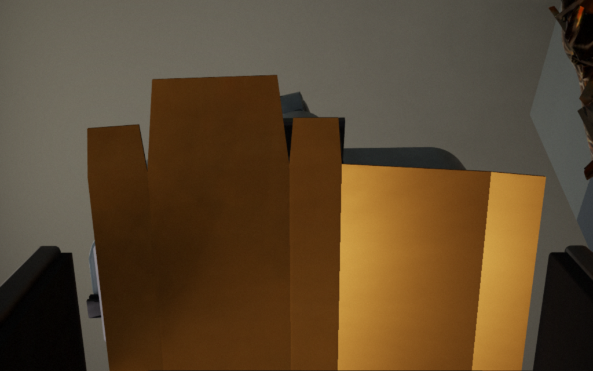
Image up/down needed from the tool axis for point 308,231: up
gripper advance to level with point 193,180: 0.005 metres
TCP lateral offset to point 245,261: left by 0.013 metres
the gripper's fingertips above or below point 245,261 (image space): below
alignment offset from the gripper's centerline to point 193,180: left by 0.022 metres, up by 0.026 metres
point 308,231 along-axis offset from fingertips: 0.008 metres
